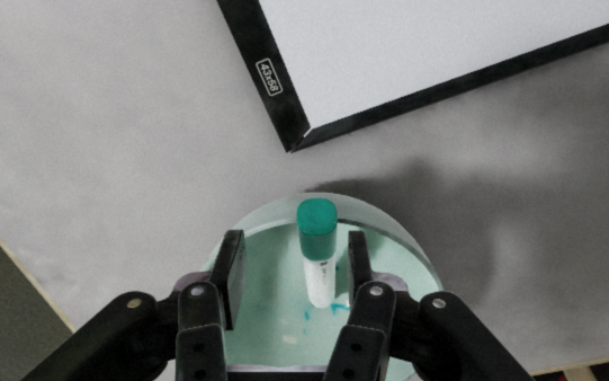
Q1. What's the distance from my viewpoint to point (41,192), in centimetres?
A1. 31.4 cm.

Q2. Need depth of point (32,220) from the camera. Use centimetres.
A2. 32.6 cm.

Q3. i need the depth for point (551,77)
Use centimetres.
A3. 25.7 cm.

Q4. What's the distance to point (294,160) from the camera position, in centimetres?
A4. 29.2 cm.

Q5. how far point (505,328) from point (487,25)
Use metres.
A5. 0.246 m.

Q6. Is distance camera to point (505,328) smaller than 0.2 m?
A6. No.

